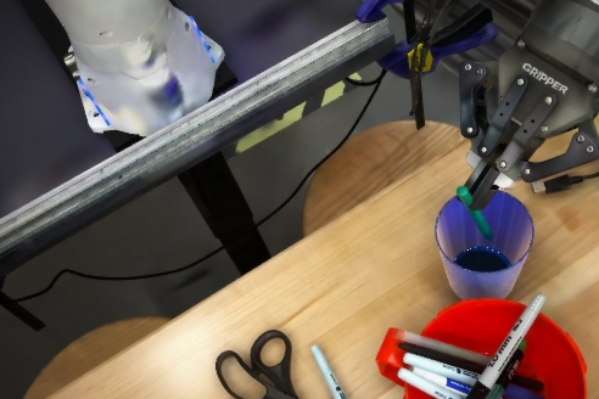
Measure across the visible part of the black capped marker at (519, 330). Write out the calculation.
Physical span ≈ 8.4 cm
Edge pixels: (484, 384), (544, 294)
Span in pixels = √((544 - 484)² + (384 - 294)²) = 108 px
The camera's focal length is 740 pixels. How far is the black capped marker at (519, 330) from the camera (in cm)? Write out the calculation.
Distance = focal length × physical span / span in pixels = 740 × 8.4 / 108 = 57.6 cm
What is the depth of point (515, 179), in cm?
54.8
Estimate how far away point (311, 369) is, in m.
0.670
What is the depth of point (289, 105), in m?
0.916
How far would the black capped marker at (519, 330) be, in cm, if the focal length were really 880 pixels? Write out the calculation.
Distance = focal length × physical span / span in pixels = 880 × 8.4 / 108 = 68.4 cm
